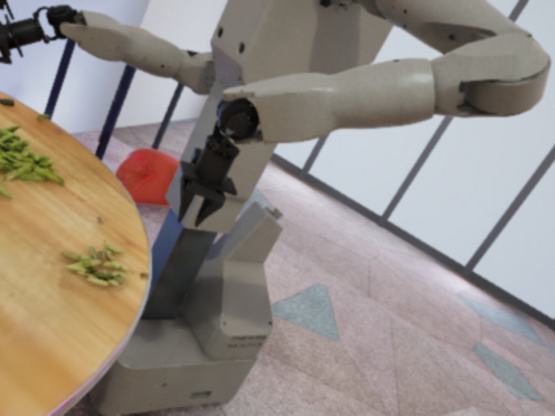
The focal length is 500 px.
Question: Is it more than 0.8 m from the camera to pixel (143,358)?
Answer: yes

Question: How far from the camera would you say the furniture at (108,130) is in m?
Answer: 2.4

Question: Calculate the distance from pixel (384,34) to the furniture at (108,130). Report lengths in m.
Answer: 1.5

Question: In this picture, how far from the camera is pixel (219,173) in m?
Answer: 0.9

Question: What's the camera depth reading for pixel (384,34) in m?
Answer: 1.3

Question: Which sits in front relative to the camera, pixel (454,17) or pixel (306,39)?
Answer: pixel (454,17)

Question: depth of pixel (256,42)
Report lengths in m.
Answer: 1.2

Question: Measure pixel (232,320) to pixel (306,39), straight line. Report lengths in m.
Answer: 0.8

